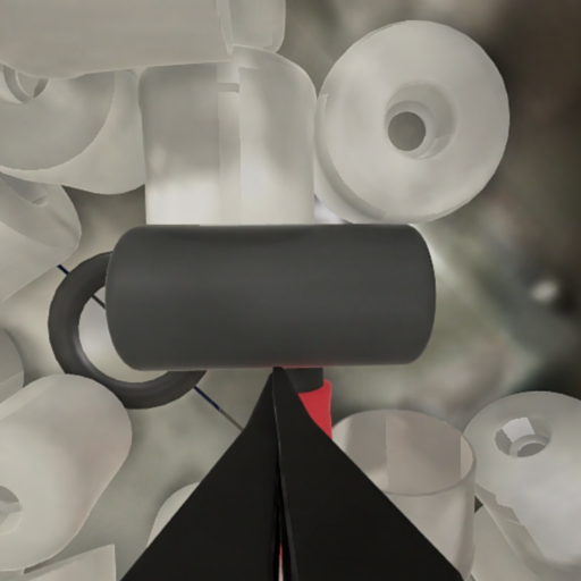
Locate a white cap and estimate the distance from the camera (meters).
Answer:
[257, 107], 0.097 meters

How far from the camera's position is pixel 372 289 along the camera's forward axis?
0.110 meters

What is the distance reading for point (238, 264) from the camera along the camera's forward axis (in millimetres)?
110

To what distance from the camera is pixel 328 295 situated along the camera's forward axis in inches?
4.30

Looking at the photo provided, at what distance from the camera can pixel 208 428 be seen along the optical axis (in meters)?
0.175

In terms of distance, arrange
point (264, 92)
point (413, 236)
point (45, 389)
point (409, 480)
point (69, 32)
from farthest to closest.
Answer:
1. point (409, 480)
2. point (45, 389)
3. point (413, 236)
4. point (264, 92)
5. point (69, 32)

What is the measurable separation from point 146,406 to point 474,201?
172 mm

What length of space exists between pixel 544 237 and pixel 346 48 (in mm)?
106

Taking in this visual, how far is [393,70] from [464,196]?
1.65 inches

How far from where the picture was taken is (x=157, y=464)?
176mm

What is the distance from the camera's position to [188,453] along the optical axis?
0.578 feet

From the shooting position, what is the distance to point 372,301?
0.110 m

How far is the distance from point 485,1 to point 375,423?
161mm

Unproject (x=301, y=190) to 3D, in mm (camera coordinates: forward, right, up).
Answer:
(111, 3, 31)

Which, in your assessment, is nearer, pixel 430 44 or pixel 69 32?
pixel 69 32

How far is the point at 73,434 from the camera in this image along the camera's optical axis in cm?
13.4

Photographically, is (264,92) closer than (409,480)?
Yes

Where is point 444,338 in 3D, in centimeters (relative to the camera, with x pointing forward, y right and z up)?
(17.0, 7.2, -2.3)
